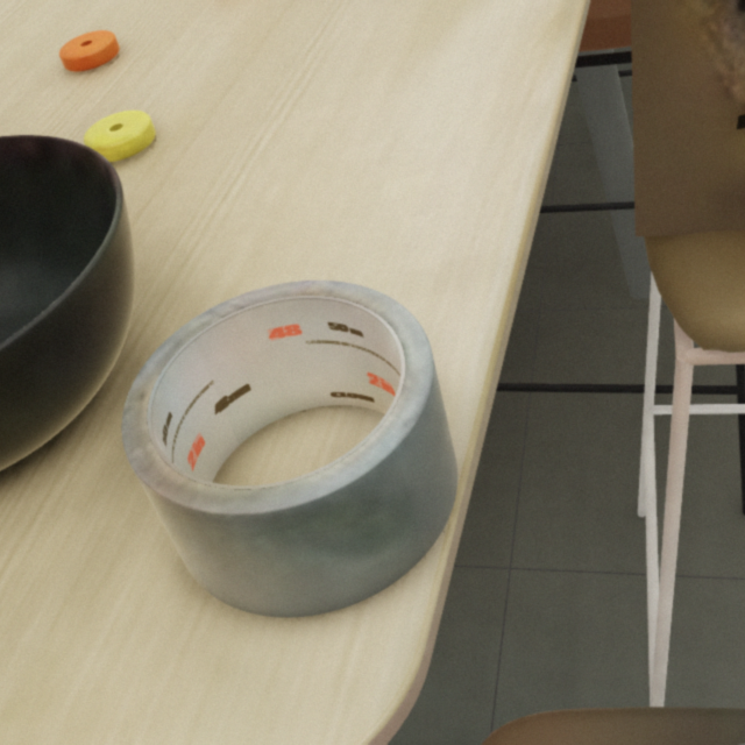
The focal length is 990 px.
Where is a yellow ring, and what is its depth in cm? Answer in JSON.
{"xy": [114, 129], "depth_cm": 53.0}
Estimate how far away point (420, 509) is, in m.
0.279
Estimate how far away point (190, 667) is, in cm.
28.2
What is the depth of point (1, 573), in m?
0.325
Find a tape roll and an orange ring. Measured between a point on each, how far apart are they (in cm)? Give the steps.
Tape roll: at (220, 375), depth ≈ 32.3 cm
Orange ring: at (86, 50), depth ≈ 61.6 cm
Gap in the image plane ≈ 23.2 cm
Depth gap = 61.6 - 32.3 = 29.3 cm
Total distance = √(gap in the image plane² + depth gap²) = √(23.2² + 29.3²) = 37.4 cm
